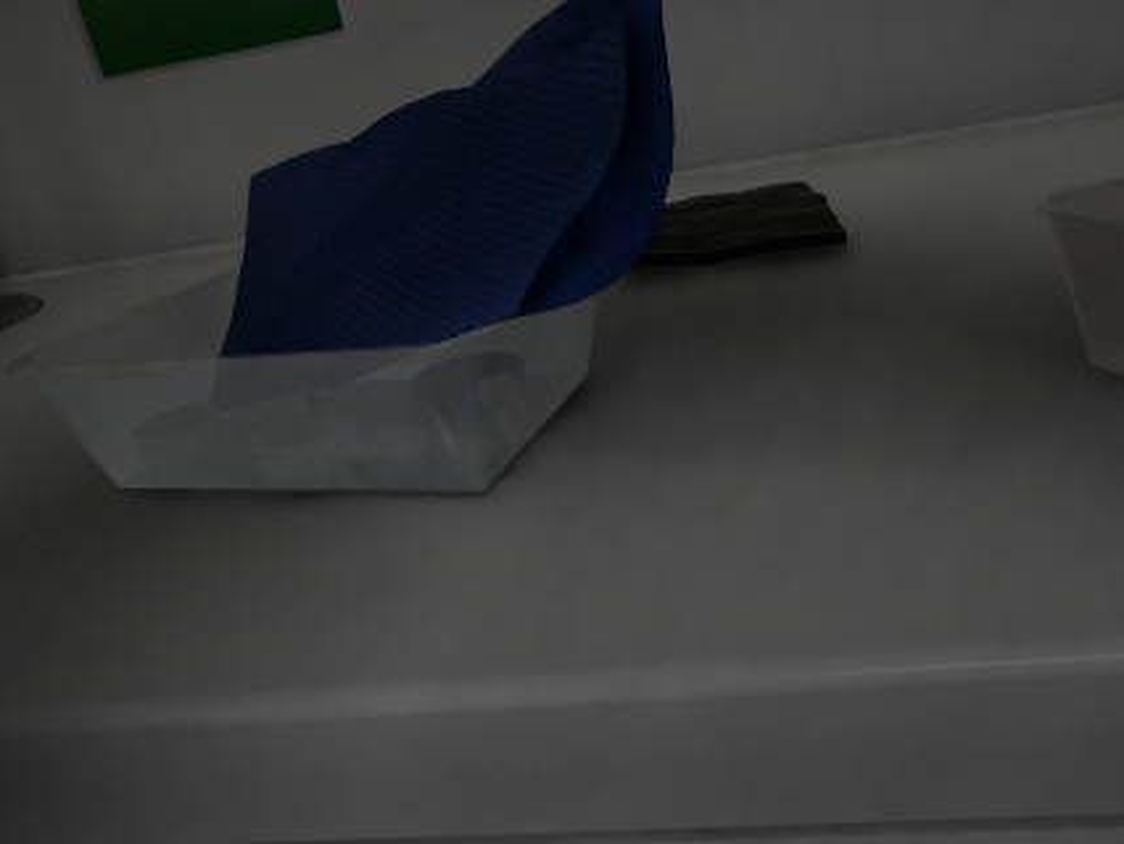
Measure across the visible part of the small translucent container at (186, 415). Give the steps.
Actual span ≈ 16.9 cm
Opposite edges: (8, 373), (577, 389)
Span in the image = √((577 − 8)² + (389 − 373)²) = 569 px
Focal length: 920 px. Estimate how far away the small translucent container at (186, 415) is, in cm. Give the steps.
Depth = focal length × actual span / span in the image = 920 × 16.9 / 569 = 27.3 cm
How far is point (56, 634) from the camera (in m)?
0.222
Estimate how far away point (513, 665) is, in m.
0.180
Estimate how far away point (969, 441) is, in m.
0.233
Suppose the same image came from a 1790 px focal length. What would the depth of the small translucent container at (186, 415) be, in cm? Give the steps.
Depth = focal length × actual span / span in the image = 1790 × 16.9 / 569 = 53.2 cm
